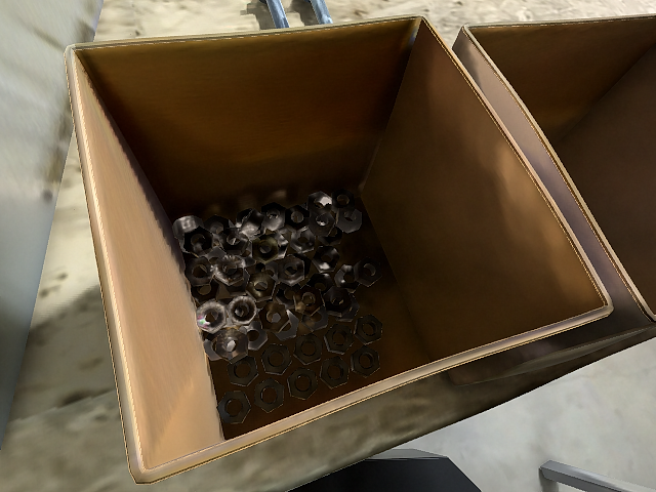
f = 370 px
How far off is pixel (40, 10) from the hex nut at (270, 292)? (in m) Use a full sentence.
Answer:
The distance of the hex nut at (270, 292) from pixel (40, 10) is about 0.19m.
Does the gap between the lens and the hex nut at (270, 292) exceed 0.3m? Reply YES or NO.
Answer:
NO
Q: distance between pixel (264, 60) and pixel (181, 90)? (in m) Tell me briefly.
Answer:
The distance separating pixel (264, 60) and pixel (181, 90) is roughly 0.03m.
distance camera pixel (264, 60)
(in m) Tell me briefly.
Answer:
The z-distance from the camera to pixel (264, 60) is 0.12m.
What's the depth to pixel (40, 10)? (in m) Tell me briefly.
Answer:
The image puts pixel (40, 10) at a depth of 0.19m.
